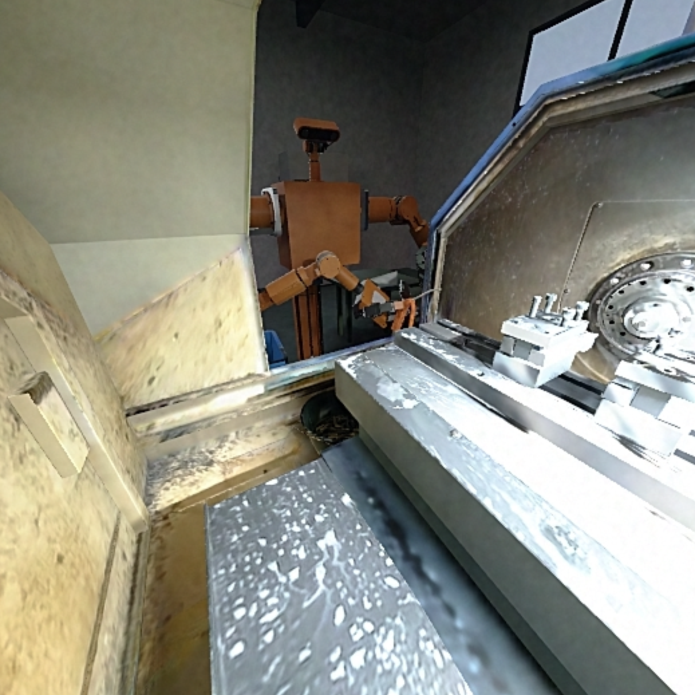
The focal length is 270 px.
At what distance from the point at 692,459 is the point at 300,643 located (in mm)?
403

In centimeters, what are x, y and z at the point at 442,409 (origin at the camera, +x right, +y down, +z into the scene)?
(12.8, 8.0, 37.5)

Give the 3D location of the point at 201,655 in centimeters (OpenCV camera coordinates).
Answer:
(-20.5, 42.7, 39.5)

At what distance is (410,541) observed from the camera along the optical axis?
0.348 meters

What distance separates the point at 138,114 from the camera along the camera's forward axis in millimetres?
319

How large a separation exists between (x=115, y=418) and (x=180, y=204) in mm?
425

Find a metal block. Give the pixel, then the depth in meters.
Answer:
[670, 406], 0.285 meters

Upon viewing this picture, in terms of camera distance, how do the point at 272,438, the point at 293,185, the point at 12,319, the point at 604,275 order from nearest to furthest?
the point at 12,319, the point at 604,275, the point at 272,438, the point at 293,185

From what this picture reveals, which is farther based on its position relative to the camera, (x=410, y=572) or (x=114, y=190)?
(x=114, y=190)

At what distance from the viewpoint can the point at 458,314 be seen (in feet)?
2.762

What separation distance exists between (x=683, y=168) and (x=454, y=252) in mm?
433

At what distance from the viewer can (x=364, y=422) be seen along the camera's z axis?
440 mm

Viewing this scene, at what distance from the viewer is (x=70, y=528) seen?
0.330m

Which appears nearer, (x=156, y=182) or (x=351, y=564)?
(x=351, y=564)

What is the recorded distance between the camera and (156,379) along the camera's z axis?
0.597m

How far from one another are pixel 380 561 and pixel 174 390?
55.6cm

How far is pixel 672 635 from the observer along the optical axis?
0.183m

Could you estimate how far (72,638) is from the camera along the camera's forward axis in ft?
0.973
